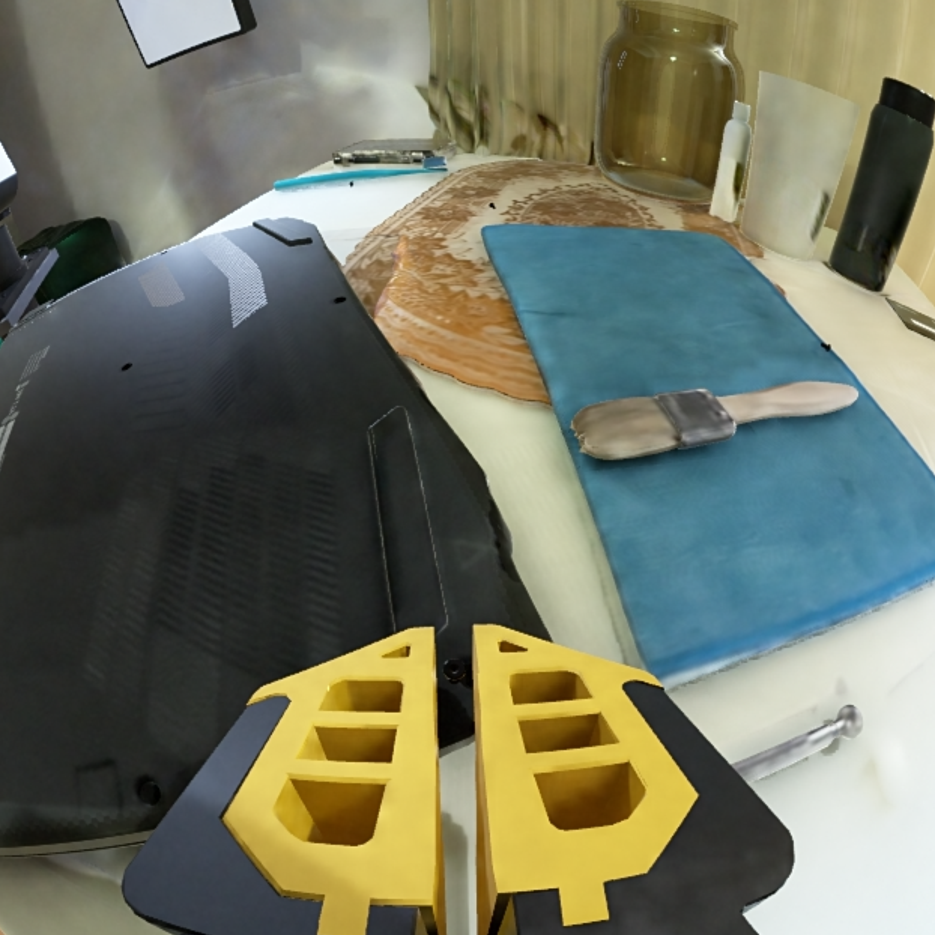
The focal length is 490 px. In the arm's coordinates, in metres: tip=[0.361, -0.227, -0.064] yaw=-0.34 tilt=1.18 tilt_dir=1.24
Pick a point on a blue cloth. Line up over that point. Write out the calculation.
Blue cloth: pixel (699, 552)
Going straight down, the gripper lands at: (455, 665)
Offset right in the image ≈ 0.077 m
Offset up in the image ≈ 0.035 m
Image right, in the arm's axes = (cos(yaw), sin(yaw)) = (cos(-0.34), sin(-0.34)) = (0.943, -0.333)
Image up, in the arm's axes = (-sin(yaw), cos(yaw)) = (0.333, 0.943)
Move = offset right × image right + offset up × image up = 0.077 × (0.943, -0.333) + 0.035 × (0.333, 0.943) = (0.084, 0.007) m
Goal = tip + move = (0.361, -0.227) + (0.084, 0.007) = (0.445, -0.220) m
Distance to move = √(0.084² + 0.007²) = 0.084 m
Lined up already (within 0.02 m)? 0.084 ≥ 0.02, so no
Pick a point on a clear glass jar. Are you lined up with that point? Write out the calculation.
Clear glass jar: pixel (666, 87)
Going straight down, the gripper lands at: (455, 665)
Offset right in the image ≈ 0.193 m
Offset up in the image ≈ 0.392 m
Image right, in the arm's axes = (cos(yaw), sin(yaw)) = (cos(-0.34), sin(-0.34)) = (0.943, -0.333)
Image up, in the arm's axes = (-sin(yaw), cos(yaw)) = (0.333, 0.943)
Move = offset right × image right + offset up × image up = 0.193 × (0.943, -0.333) + 0.392 × (0.333, 0.943) = (0.313, 0.305) m
Goal = tip + move = (0.361, -0.227) + (0.313, 0.305) = (0.674, 0.078) m
Distance to move = √(0.313² + 0.305²) = 0.437 m
Lined up (within 0.02 m)? 0.437 ≥ 0.02, so no
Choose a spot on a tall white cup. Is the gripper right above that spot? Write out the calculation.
Tall white cup: pixel (791, 227)
Going straight down, the gripper lands at: (455, 665)
Offset right in the image ≈ 0.283 m
Offset up in the image ≈ 0.300 m
Image right, in the arm's axes = (cos(yaw), sin(yaw)) = (cos(-0.34), sin(-0.34)) = (0.943, -0.333)
Image up, in the arm's axes = (-sin(yaw), cos(yaw)) = (0.333, 0.943)
Move = offset right × image right + offset up × image up = 0.283 × (0.943, -0.333) + 0.300 × (0.333, 0.943) = (0.367, 0.189) m
Goal = tip + move = (0.361, -0.227) + (0.367, 0.189) = (0.728, -0.038) m
Distance to move = √(0.367² + 0.189²) = 0.413 m
Lined up (within 0.02 m)? 0.413 ≥ 0.02, so no
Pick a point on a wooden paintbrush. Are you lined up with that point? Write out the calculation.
Wooden paintbrush: pixel (641, 420)
Going straight down, the gripper lands at: (455, 665)
Offset right in the image ≈ 0.068 m
Offset up in the image ≈ 0.084 m
Image right, in the arm's axes = (cos(yaw), sin(yaw)) = (cos(-0.34), sin(-0.34)) = (0.943, -0.333)
Image up, in the arm's axes = (-sin(yaw), cos(yaw)) = (0.333, 0.943)
Move = offset right × image right + offset up × image up = 0.068 × (0.943, -0.333) + 0.084 × (0.333, 0.943) = (0.092, 0.057) m
Goal = tip + move = (0.361, -0.227) + (0.092, 0.057) = (0.453, -0.170) m
Distance to move = √(0.092² + 0.057²) = 0.108 m
Lined up (within 0.02 m)? 0.108 ≥ 0.02, so no
